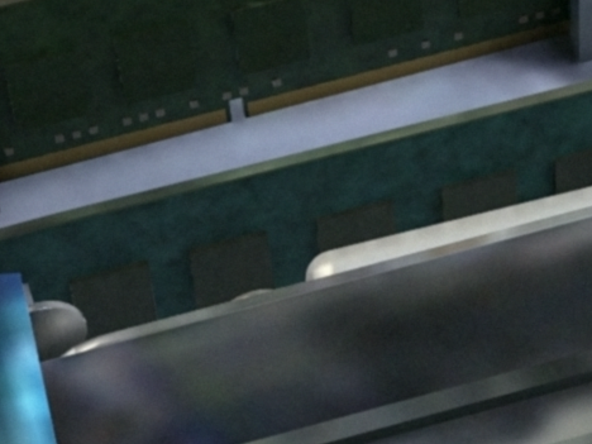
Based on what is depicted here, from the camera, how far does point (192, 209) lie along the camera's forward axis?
0.354 meters

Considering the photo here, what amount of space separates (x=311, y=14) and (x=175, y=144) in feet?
0.083

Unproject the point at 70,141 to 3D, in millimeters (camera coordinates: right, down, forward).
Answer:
(-29, -10, 394)

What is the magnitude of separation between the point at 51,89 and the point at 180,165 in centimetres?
2.1

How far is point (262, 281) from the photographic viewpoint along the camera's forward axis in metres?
0.365

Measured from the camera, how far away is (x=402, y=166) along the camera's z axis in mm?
358

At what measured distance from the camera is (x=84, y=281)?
0.357 metres

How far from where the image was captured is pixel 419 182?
360 millimetres

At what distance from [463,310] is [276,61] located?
217 mm

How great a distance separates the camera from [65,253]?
354 millimetres

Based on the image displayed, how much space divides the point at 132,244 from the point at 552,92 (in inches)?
2.01

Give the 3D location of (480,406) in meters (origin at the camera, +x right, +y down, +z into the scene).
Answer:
(0.010, 0.010, 0.172)

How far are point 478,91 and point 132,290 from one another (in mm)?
63

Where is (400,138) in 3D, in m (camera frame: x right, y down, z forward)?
(0.012, -0.009, 0.354)

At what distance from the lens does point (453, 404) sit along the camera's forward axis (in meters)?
0.172

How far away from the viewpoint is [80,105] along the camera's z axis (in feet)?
1.275

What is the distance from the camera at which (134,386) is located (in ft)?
0.576
